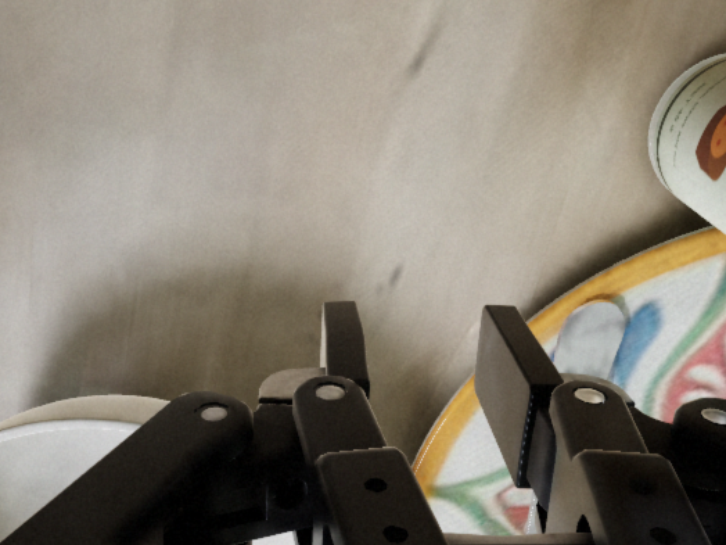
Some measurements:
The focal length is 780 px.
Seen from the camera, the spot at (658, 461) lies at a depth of 10.5 cm.
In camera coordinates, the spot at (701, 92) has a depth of 21.4 cm.
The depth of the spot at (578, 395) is 12.8 cm.
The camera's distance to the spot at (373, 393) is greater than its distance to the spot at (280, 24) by 5.1 cm.
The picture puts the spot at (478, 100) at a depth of 23.4 cm.
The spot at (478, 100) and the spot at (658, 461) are 14.9 cm apart.
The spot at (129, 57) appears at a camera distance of 22.5 cm.
